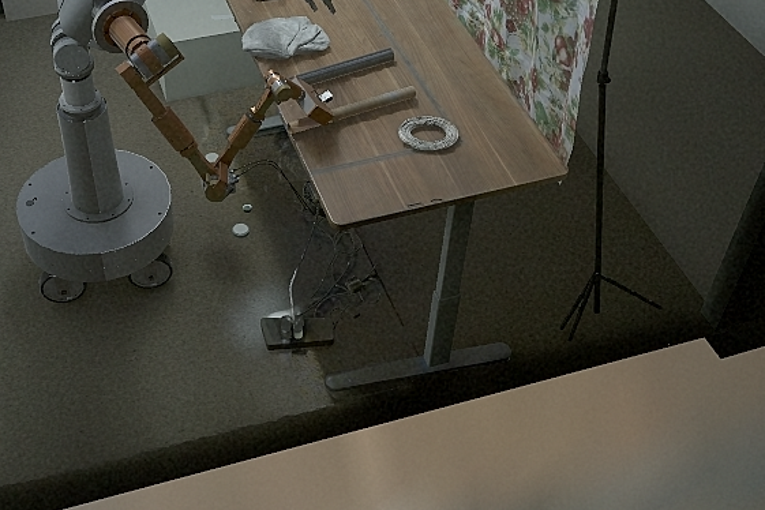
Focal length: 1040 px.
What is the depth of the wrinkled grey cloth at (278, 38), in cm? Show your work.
Actual span ≈ 28.1 cm
Endpoints: (241, 41), (325, 35)
Span in pixels = √((325 − 241)² + (41 − 35)²) = 84 px
Depth = focal length × actual span ÷ span in pixels = 1040 × 28.1 ÷ 84 = 347.9 cm
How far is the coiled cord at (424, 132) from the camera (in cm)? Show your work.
Actual span ≈ 18.0 cm
Endpoints: (398, 132), (458, 132)
Span in pixels = 458 − 398 = 60 px
Depth = focal length × actual span ÷ span in pixels = 1040 × 18.0 ÷ 60 = 312.0 cm
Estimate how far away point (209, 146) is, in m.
4.44
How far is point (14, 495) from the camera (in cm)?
324.8
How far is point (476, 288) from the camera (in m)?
3.91
